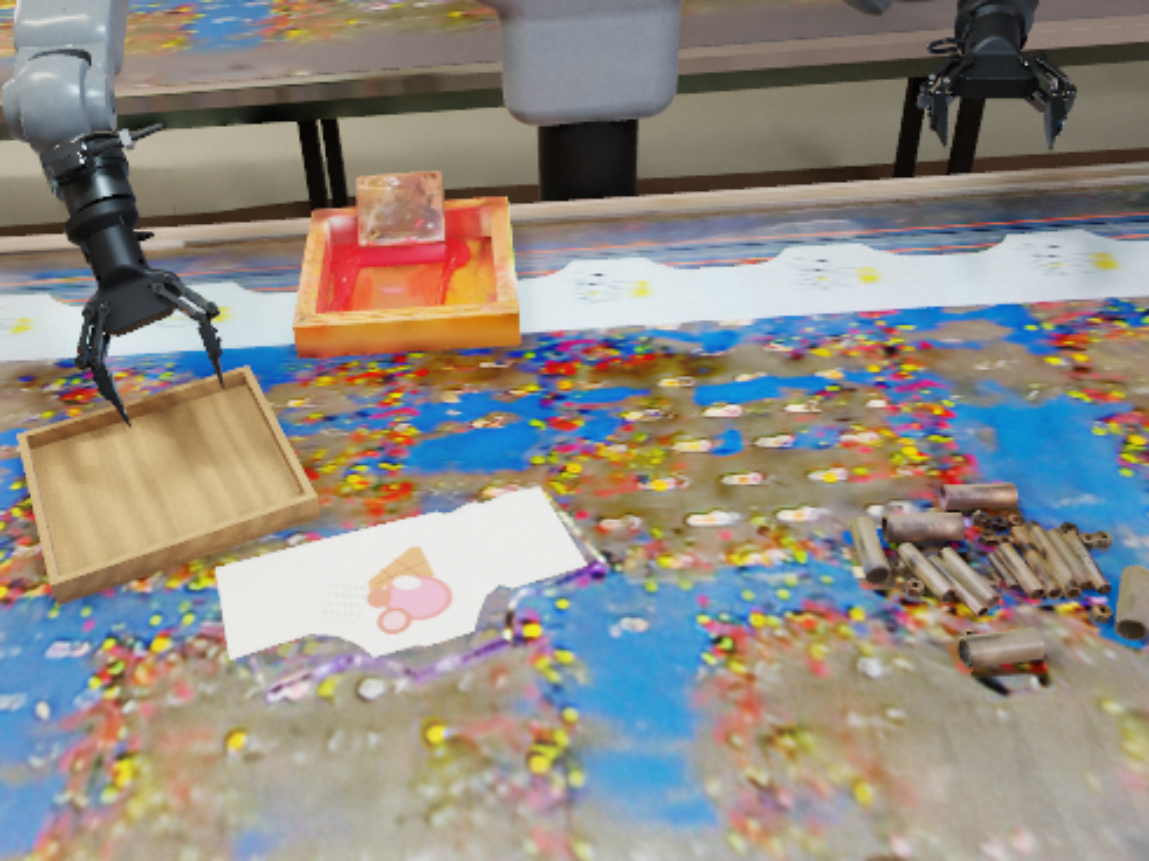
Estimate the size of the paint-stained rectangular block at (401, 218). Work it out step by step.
Real size ≈ 11.1 cm
Endpoints: (399, 173), (403, 263)
Size in pixels = √((403 - 399)² + (263 - 173)²) = 90 px
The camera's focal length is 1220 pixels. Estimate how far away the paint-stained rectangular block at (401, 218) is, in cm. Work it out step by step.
Distance from the camera = focal length · real size / size in pixels = 1220 · 11.1 / 90 = 150.5 cm
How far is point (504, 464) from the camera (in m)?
1.15
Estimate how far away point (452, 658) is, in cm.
96.5
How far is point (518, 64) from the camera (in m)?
1.46
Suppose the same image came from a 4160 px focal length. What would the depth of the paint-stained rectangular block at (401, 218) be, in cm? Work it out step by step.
Distance from the camera = focal length · real size / size in pixels = 4160 · 11.1 / 90 = 513.1 cm
